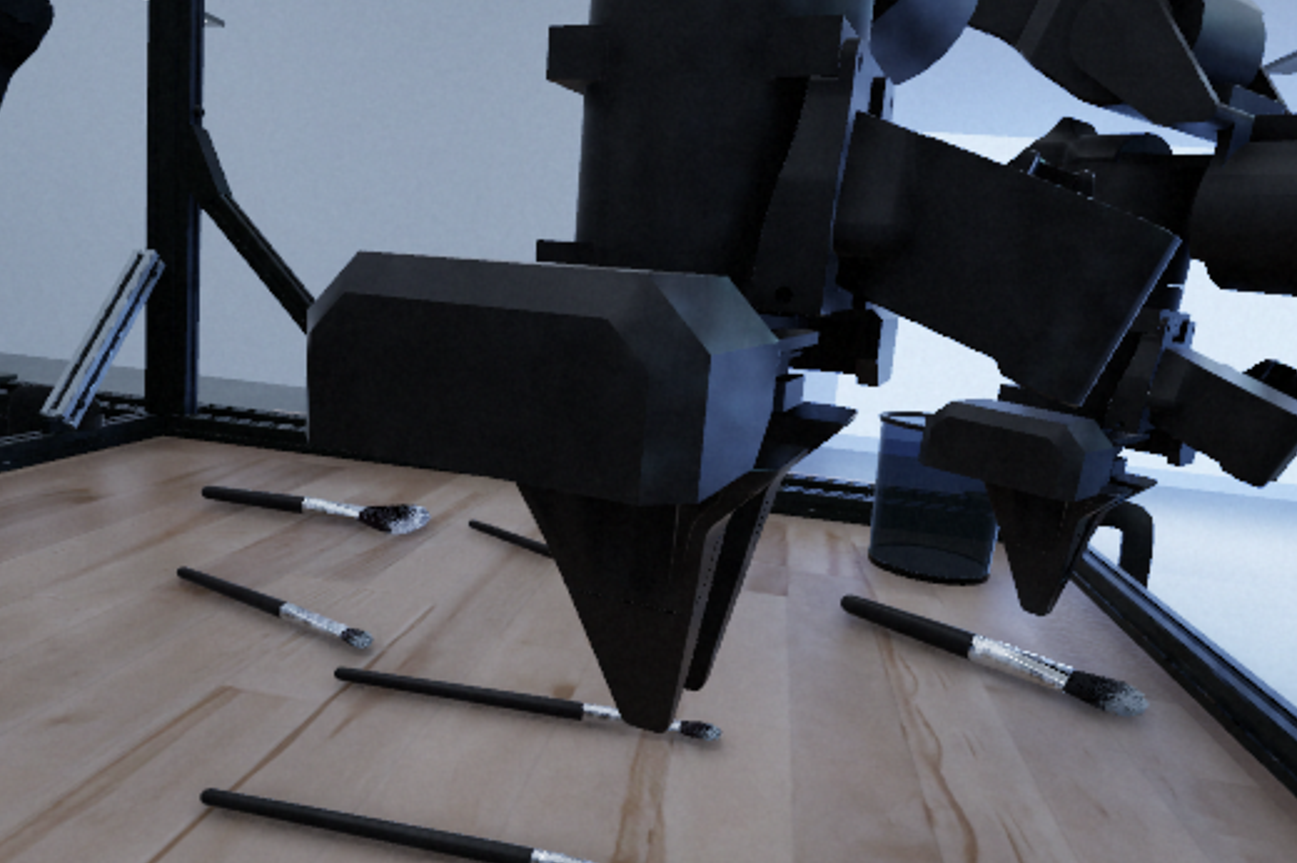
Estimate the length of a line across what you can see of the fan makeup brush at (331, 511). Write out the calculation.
Physical size: about 13.3 cm
Opposite edges: (230, 502), (428, 521)
Apparent size = sqrt((428 - 230)^2 + (521 - 502)^2) = 199 px
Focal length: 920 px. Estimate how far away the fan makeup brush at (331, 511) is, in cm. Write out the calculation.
Depth = focal length * physical size / apparent size = 920 * 13.3 / 199 = 61.5 cm
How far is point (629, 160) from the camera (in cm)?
17.4
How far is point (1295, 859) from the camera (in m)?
0.308
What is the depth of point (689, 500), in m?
0.113
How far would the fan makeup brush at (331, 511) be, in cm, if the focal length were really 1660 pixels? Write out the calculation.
Depth = focal length * physical size / apparent size = 1660 * 13.3 / 199 = 110.9 cm
